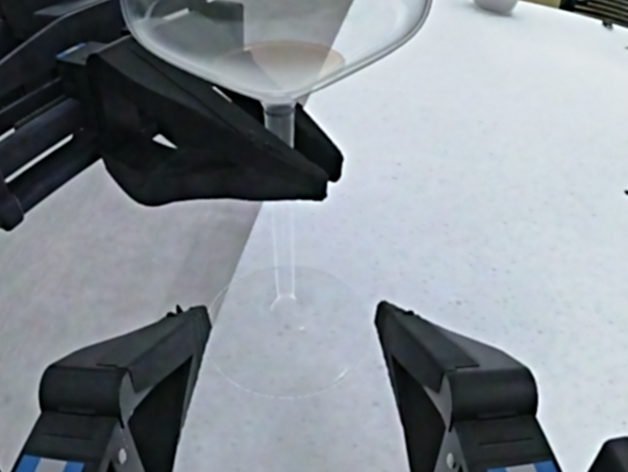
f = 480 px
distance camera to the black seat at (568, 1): 157.5 centimeters
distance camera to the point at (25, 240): 162.8 centimeters
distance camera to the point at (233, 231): 167.0 centimeters
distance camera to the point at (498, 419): 8.2 centimeters
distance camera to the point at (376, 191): 30.4 centimeters
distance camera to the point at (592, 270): 25.2 centimeters
